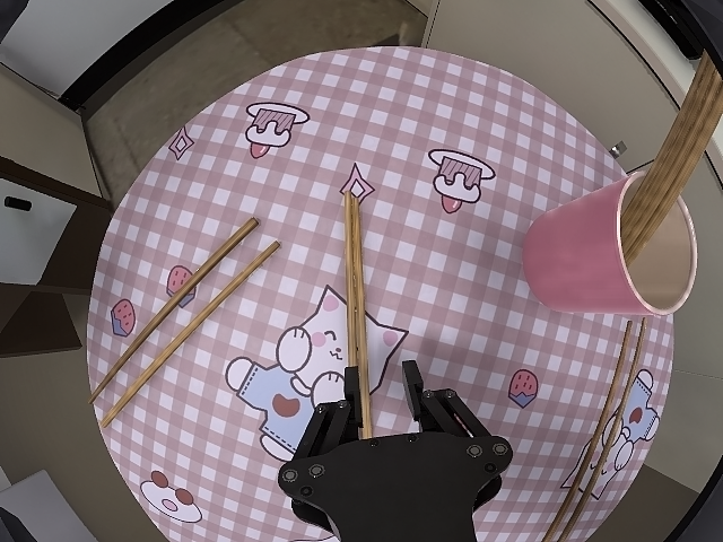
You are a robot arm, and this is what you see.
Query: What's the camera's distance to the wooden chopstick near x=608, y=404? Tell me briefly.
Result: Approximately 23.1 cm.
Query: What is the depth value of the surface at x=598, y=251? Tell me briefly.
Result: Close to 15.1 cm.
Query: Give me the range from the camera to the surface at x=599, y=461. Tell me briefly.
Result: Approximately 22.9 cm.
Query: Which of the surface at x=548, y=215 or the surface at x=685, y=271 is the shorter distance from the camera? Answer in a sentence.
Result: It looks like the surface at x=685, y=271 is nearer.
Query: Of the surface at x=429, y=445 and the surface at x=157, y=317, which is a longer way from the camera? Answer in a sentence.
Result: My answer is the surface at x=157, y=317.
Query: How far away does the surface at x=369, y=484 sit from the point where this was shot? Answer in a sentence.
Result: I'd estimate 10.2 cm.
